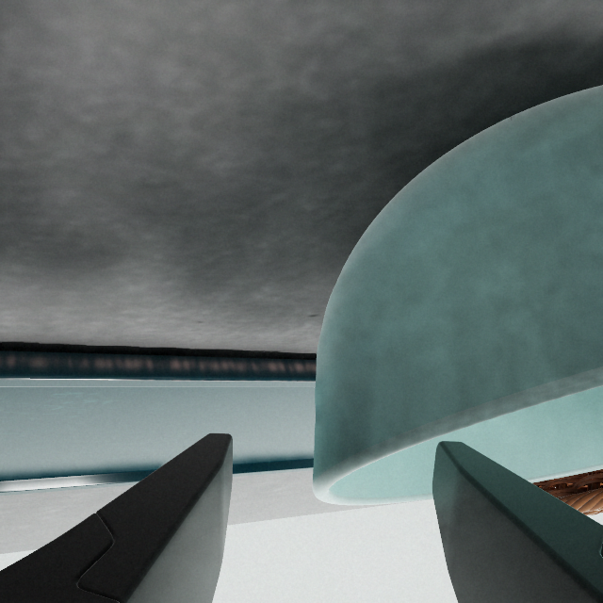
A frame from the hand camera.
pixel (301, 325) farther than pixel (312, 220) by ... 0.056 m
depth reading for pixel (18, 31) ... 0.082 m
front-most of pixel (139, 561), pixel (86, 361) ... pixel (139, 561)
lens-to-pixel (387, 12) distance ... 0.090 m
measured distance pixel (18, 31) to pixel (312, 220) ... 0.072 m
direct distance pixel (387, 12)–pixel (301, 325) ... 0.117 m
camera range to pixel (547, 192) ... 0.076 m
